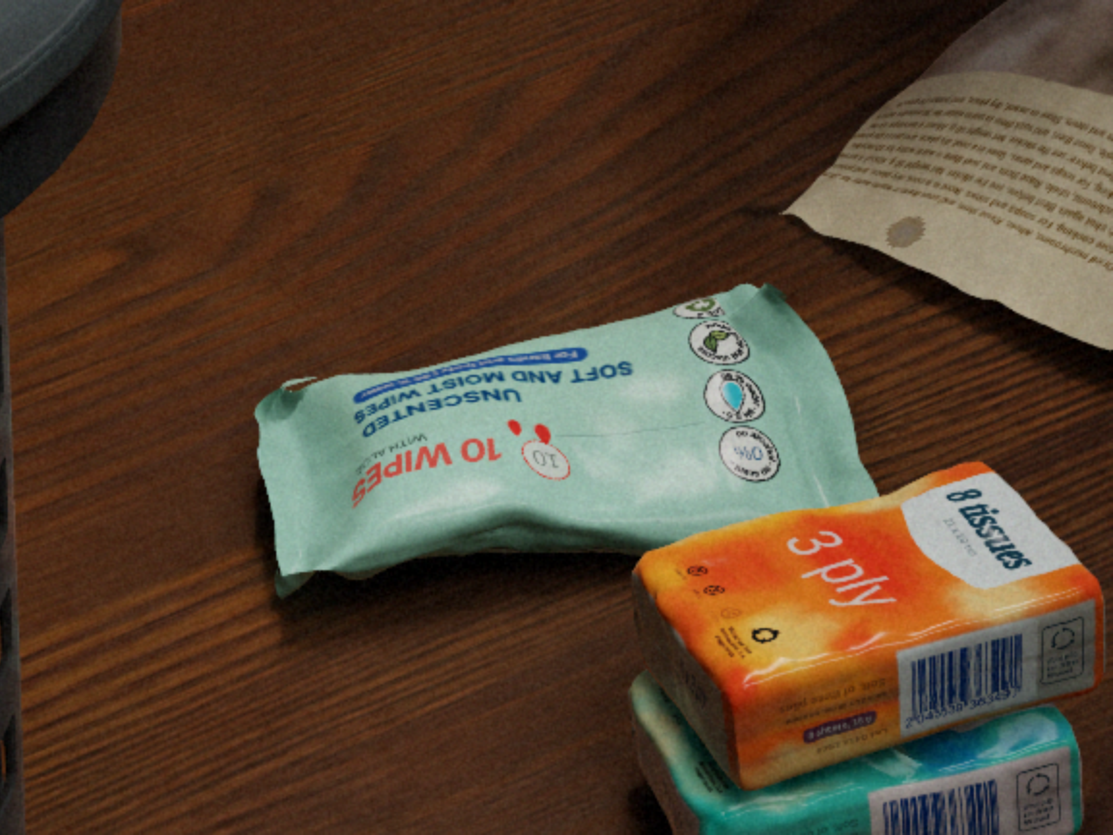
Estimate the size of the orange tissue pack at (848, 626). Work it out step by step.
Actual span ≈ 7.9 cm
Endpoints: (657, 681), (1078, 560)
Apparent span = sqrt((1078 - 657)^2 + (681 - 560)^2) = 438 px
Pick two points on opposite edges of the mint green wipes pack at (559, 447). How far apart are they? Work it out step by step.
Actual span ≈ 11.7 cm
Endpoints: (272, 509), (842, 388)
Apparent span = sqrt((842 - 272)^2 + (509 - 388)^2) = 583 px
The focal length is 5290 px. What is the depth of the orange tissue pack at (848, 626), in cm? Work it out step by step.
Distance = focal length * actual span / apparent span = 5290 * 7.9 / 438 = 95.4 cm
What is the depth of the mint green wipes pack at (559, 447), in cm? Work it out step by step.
Distance = focal length * actual span / apparent span = 5290 * 11.7 / 583 = 106.2 cm
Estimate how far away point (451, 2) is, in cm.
124.2
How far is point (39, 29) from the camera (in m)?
0.67
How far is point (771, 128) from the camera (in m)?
1.18
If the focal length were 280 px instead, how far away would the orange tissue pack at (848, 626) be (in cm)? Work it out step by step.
Distance = focal length * actual span / apparent span = 280 * 7.9 / 438 = 5.1 cm
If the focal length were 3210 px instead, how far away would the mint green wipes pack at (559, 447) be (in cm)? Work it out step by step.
Distance = focal length * actual span / apparent span = 3210 * 11.7 / 583 = 64.4 cm
